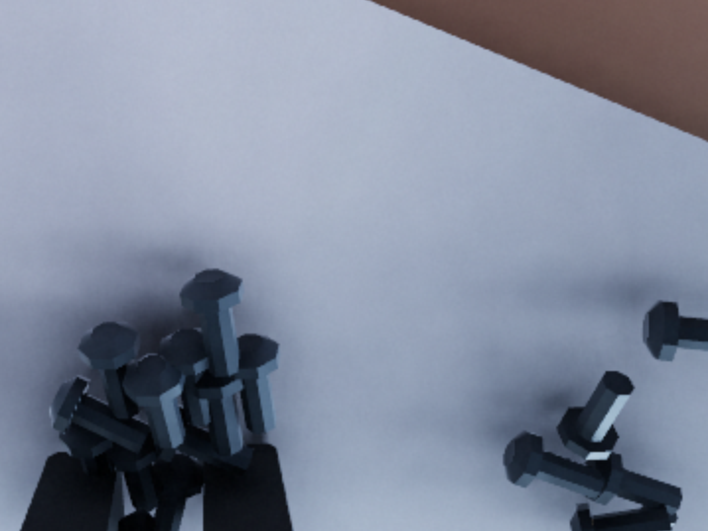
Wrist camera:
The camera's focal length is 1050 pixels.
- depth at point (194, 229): 9.0 centimetres
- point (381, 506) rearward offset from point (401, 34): 3.3 centimetres
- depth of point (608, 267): 9.8 centimetres
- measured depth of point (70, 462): 10.2 centimetres
